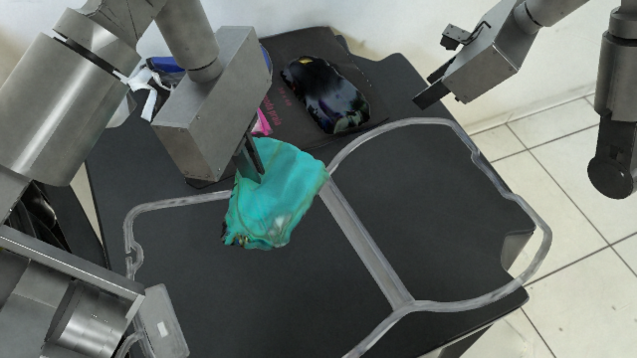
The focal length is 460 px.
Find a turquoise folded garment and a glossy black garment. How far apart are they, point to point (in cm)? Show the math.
Turquoise folded garment: pixel (288, 176), depth ~ 62.9 cm
Glossy black garment: pixel (325, 88), depth ~ 90.8 cm
Gap in the image plane ~ 18.4 cm
Depth gap = 90.8 - 62.9 = 27.9 cm
Distance = sqrt(gap in the image plane**2 + depth gap**2) = sqrt(18.4**2 + 27.9**2) = 33.4 cm
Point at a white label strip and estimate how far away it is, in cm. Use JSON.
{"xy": [146, 113], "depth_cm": 85.8}
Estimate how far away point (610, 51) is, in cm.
51.6
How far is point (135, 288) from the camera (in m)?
0.393
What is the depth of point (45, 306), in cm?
34.2
